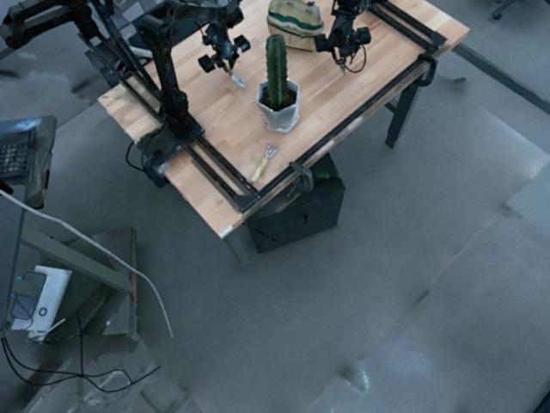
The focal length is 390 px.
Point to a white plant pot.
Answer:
(276,116)

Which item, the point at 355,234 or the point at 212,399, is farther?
the point at 355,234

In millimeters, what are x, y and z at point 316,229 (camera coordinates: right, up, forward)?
(216, -118, 2044)

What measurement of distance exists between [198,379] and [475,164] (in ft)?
6.09

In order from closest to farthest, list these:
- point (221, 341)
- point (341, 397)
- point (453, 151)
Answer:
1. point (341, 397)
2. point (221, 341)
3. point (453, 151)

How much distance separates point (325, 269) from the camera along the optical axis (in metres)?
2.04

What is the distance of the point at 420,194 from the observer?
215.9 cm

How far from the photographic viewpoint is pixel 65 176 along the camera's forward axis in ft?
7.69

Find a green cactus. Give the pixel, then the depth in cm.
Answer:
[276, 86], 119.6 cm

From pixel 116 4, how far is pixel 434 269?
7.022 ft

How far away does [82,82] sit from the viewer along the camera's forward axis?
2610mm

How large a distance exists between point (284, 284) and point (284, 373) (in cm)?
42.2

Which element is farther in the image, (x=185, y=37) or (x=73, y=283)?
(x=73, y=283)

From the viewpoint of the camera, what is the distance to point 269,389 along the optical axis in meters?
1.84

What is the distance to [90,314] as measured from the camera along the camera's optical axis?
6.246 ft

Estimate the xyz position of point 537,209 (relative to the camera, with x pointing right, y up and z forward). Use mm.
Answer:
(1392, -16, 2087)

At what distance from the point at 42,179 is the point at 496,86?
2.46 metres

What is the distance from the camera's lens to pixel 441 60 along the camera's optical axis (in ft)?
8.18

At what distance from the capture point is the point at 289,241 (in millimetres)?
2066
